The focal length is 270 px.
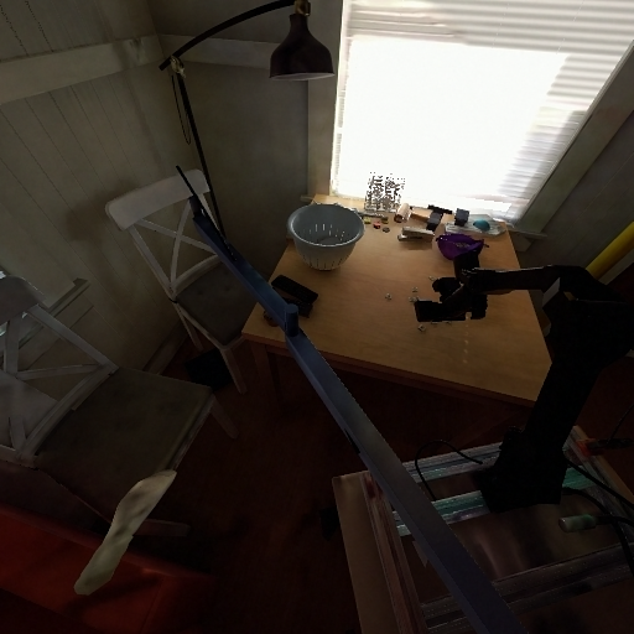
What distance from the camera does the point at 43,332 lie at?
0.902 metres

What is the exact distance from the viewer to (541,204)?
1.185 m

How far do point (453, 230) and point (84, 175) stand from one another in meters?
1.412

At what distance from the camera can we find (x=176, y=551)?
106.0 centimetres

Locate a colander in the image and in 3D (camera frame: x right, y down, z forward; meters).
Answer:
(308, 250), at (-0.026, -0.215, 0.886)

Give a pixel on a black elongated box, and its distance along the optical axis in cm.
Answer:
(292, 289), 90.8 cm

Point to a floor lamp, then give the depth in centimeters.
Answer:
[312,55], 77.7 centimeters

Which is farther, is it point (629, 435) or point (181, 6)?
point (629, 435)

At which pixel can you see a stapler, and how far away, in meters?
[415, 235], 1.112 meters

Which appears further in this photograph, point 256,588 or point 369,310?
point 256,588

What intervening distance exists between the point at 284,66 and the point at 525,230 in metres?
1.225

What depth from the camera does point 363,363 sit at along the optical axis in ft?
2.558

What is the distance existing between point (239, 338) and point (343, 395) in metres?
0.969

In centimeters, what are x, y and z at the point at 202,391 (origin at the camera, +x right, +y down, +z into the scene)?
(-40.0, 26.2, 95.3)

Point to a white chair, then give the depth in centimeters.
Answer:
(145, 436), 85.6 centimeters

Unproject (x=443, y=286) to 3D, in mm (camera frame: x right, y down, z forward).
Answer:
(342, -82, 735)

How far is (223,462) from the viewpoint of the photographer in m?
1.260

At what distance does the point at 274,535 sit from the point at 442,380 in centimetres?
94.3

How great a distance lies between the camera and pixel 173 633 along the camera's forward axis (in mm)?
589

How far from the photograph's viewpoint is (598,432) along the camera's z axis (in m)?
1.388

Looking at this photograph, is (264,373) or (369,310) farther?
(264,373)

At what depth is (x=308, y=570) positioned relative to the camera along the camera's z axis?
1036mm
